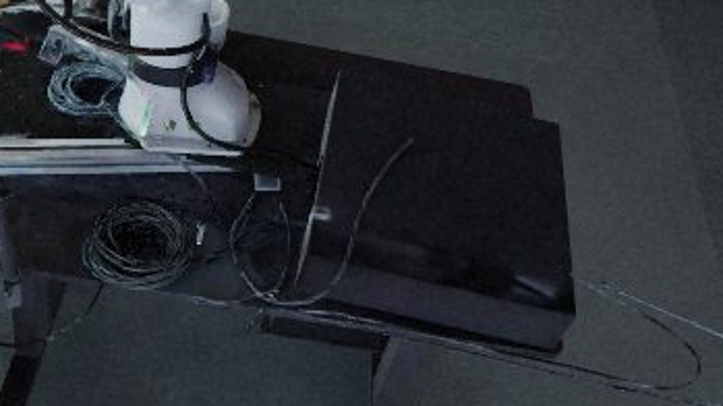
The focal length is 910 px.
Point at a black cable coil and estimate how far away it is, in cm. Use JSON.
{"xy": [183, 251], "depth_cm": 129.5}
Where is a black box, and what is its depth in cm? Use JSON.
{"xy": [450, 264], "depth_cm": 129.9}
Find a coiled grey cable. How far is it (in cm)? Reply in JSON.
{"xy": [83, 106], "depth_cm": 146.1}
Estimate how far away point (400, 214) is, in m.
1.344
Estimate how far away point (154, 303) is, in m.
2.161
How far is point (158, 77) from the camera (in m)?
1.332
